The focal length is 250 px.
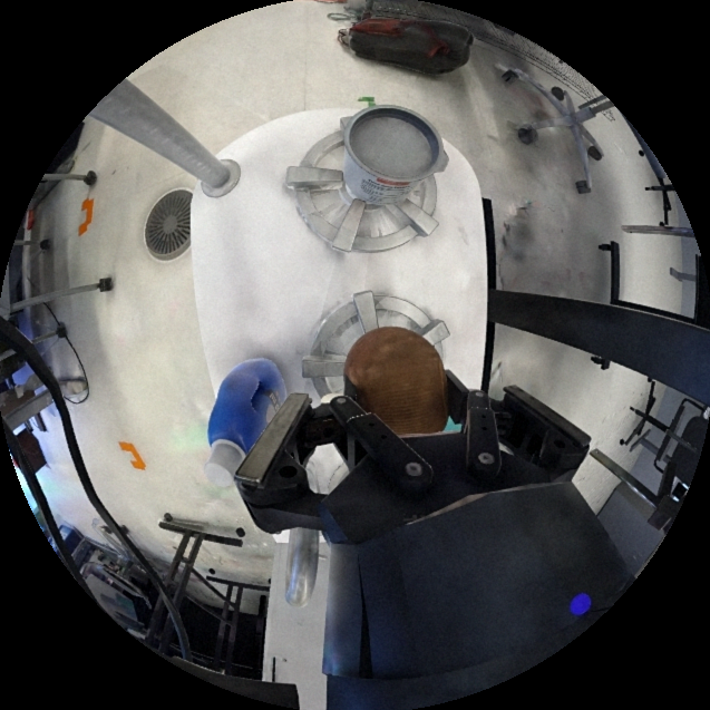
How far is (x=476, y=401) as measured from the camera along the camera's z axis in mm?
113

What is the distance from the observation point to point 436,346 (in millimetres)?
232

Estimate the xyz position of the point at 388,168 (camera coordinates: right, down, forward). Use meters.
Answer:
(0.022, -0.123, 0.131)

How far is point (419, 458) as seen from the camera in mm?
73

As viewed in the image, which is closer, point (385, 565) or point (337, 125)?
point (385, 565)

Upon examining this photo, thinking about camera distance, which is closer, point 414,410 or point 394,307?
point 414,410

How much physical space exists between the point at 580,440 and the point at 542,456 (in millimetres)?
18

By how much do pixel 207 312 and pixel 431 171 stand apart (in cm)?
22.7

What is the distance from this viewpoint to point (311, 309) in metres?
0.223

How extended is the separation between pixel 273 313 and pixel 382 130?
180 millimetres

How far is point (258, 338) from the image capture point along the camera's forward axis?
8.89 inches

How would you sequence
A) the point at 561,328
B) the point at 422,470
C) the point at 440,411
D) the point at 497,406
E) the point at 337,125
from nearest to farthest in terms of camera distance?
the point at 422,470, the point at 497,406, the point at 440,411, the point at 337,125, the point at 561,328

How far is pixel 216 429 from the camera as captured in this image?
0.136m

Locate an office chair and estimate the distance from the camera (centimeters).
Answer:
[526,133], 47.1 centimeters

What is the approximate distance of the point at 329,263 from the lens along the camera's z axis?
0.697ft

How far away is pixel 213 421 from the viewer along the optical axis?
14.0 cm

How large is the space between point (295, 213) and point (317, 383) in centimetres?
16.1

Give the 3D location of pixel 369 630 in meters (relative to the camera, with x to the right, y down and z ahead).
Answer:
(0.002, 0.048, 0.024)

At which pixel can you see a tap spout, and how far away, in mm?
[298, 571], 132 mm
